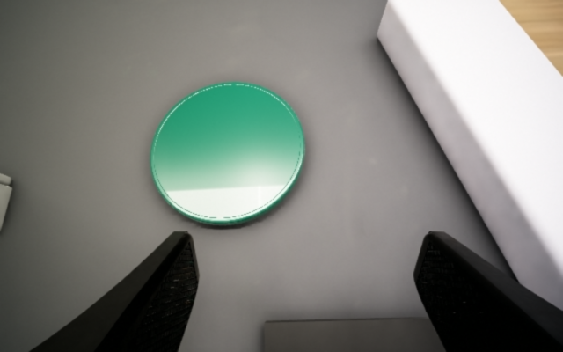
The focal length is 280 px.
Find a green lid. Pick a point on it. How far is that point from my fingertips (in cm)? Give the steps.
Where the fingertips would meet: at (307, 253), depth ≈ 9.4 cm
Green lid: at (226, 181), depth ≈ 14.8 cm
Ahead = object depth − fingertip depth = 14.8 − 9.4 = 5.4 cm
Right of the fingertips ≈ -3.8 cm
Down from the fingertips ≈ -2.3 cm
Total distance = √(ahead² + right² + down²) = √(5.4² + (-3.8)² + (-2.3)²) = 7.0 cm
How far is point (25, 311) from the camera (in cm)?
13.9
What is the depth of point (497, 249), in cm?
13.7
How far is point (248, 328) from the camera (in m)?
0.13
